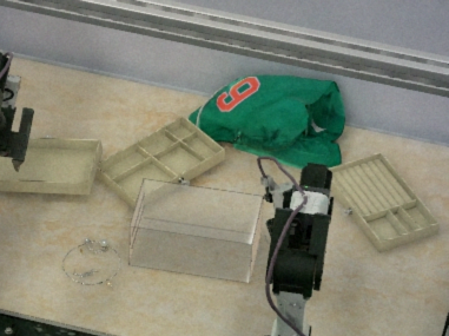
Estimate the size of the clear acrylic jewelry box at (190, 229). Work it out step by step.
True span ≈ 24.8 cm
Opposite edges: (131, 220), (260, 240)
Span in pixels = √((260 - 131)² + (240 - 220)²) = 131 px
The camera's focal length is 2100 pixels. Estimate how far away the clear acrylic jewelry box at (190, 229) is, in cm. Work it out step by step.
Distance = focal length × true span / span in pixels = 2100 × 24.8 / 131 = 397.6 cm
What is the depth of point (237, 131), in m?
4.200
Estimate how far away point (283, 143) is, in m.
4.164
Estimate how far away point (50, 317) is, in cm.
388.7
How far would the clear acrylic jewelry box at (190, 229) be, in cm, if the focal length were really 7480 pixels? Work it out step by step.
Distance = focal length × true span / span in pixels = 7480 × 24.8 / 131 = 1416.1 cm
